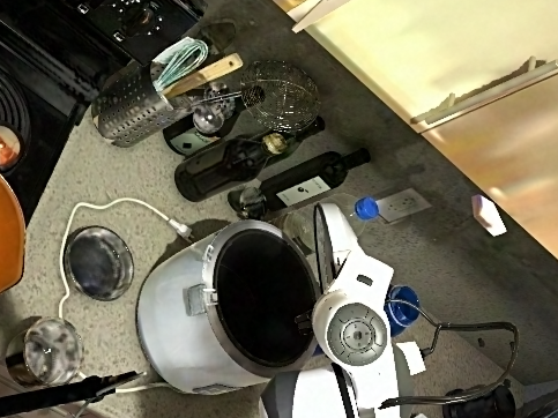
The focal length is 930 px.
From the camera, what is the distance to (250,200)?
1.82 m

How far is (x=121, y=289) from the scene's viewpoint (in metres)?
1.60

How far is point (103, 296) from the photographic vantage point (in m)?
1.59

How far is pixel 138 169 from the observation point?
1.73 metres

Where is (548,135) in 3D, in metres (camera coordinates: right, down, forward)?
(0.369, -0.101, 1.285)

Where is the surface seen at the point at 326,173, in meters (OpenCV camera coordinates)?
(0.091, -0.068, 1.803)

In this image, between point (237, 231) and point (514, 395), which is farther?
point (514, 395)

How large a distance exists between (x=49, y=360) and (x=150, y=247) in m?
0.31

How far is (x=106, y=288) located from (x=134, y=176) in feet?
0.76

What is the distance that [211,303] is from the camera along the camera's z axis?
58.00 inches

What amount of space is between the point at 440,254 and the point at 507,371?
933mm

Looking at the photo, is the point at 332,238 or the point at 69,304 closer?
the point at 332,238

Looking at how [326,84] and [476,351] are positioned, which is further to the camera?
[476,351]

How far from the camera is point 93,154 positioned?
1.67 meters

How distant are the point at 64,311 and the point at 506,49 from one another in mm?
818

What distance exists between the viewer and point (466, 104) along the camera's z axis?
122.0cm

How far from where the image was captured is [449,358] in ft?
7.33

